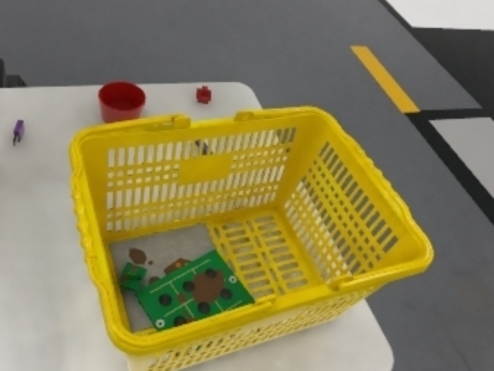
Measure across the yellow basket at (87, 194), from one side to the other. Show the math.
Physical size ~ 27.1 cm
Edges: (214, 120), (284, 335)
Size in the image = sqrt((284 - 214)**2 + (335 - 120)**2) = 226 px
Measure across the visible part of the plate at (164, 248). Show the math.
Physical size ~ 14.1 cm
Edges: (114, 268), (215, 246)
Size in the image = sqrt((215 - 114)**2 + (268 - 246)**2) = 103 px
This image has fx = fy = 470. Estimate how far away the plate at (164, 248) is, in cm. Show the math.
Depth = focal length * physical size / size in the image = 470 * 14.1 / 103 = 64.3 cm
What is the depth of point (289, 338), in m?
0.60
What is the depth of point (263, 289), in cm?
63.4
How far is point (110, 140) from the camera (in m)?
0.54
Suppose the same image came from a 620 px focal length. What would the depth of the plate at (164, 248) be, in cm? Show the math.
Depth = focal length * physical size / size in the image = 620 * 14.1 / 103 = 84.9 cm
